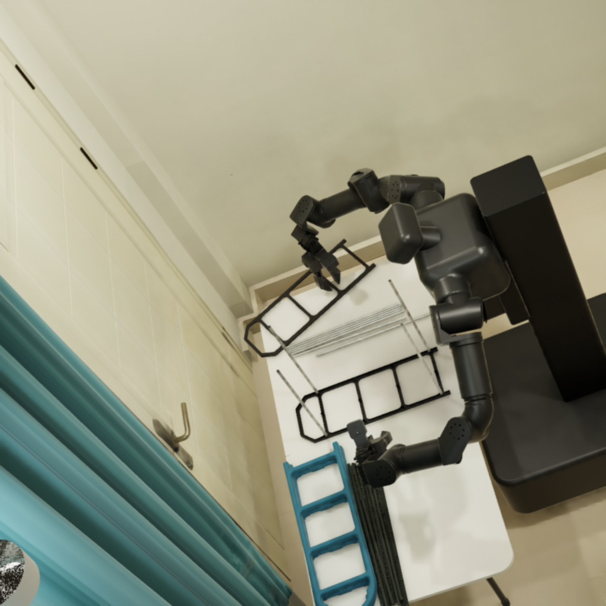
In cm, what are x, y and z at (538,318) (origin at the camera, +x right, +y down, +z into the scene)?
(69.5, 4.6, 372.7)

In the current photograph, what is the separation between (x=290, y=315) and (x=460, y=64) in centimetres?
108.0

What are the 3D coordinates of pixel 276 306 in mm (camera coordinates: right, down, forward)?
(-94, 11, 4403)

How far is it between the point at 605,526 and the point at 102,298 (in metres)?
1.820

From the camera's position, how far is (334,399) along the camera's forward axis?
4088 millimetres

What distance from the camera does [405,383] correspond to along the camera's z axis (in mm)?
4020

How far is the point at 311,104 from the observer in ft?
14.792

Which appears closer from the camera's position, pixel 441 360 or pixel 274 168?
pixel 441 360

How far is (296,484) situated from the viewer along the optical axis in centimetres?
395.1

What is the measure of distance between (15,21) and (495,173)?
1.530 meters

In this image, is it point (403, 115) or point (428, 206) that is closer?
point (428, 206)

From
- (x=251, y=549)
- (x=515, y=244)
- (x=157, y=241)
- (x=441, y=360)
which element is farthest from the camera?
(x=157, y=241)

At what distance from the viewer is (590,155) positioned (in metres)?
4.928

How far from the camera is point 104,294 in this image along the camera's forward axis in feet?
12.149

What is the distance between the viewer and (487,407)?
3.326 meters

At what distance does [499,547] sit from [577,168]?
6.265 ft

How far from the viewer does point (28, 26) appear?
383.0 cm
